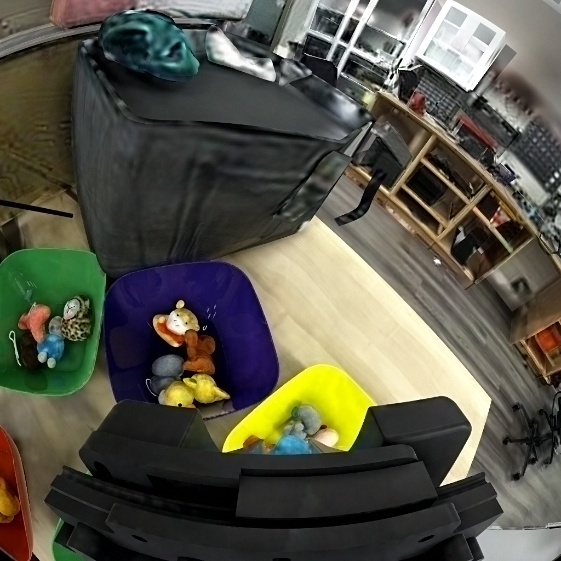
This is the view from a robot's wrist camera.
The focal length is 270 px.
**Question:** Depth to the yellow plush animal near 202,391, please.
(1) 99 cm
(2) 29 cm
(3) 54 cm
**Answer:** 2

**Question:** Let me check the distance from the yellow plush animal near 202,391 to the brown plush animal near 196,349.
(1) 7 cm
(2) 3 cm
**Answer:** 1

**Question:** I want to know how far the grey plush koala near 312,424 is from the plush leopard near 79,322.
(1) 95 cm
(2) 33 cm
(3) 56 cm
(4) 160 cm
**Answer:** 2

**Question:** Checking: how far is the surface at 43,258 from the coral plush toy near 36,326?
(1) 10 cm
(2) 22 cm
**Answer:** 1

